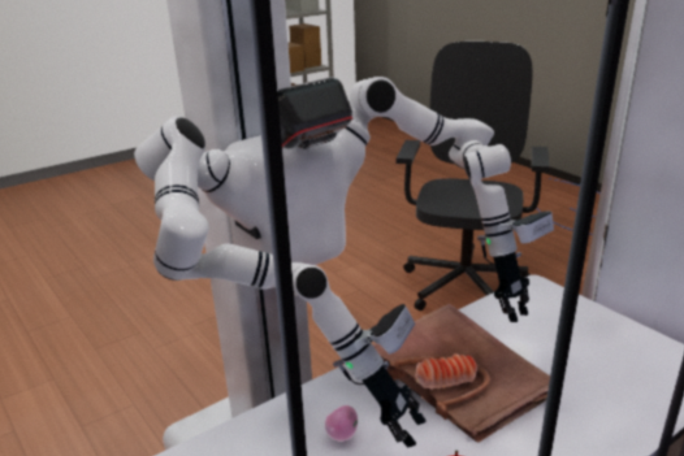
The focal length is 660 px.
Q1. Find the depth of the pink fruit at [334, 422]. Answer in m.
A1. 1.27 m

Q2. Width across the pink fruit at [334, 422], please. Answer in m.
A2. 0.06 m

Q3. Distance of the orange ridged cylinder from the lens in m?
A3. 1.38 m

